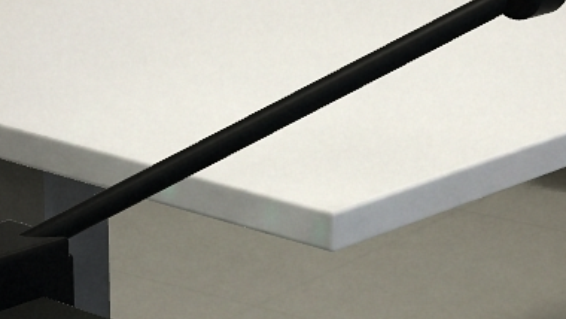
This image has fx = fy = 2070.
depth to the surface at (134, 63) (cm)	151
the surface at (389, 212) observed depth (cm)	121
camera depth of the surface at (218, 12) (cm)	169
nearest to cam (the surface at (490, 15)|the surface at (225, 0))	surface at (490, 15)
